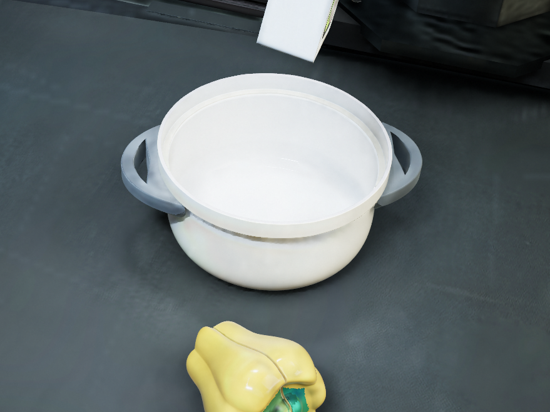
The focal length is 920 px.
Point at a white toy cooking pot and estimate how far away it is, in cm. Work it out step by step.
Location: (219, 152)
Endpoints: (181, 98), (360, 249)
Size in the image = sqrt((360 - 181)^2 + (249 - 98)^2) = 234 px
Actual size: about 12.3 cm
Depth = focal length * actual size / size in the image = 920 * 12.3 / 234 = 48.4 cm
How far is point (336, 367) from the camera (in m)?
0.43
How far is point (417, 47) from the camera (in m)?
0.57
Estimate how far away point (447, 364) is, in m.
0.44
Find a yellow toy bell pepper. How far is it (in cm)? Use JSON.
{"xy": [300, 389], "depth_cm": 38.0}
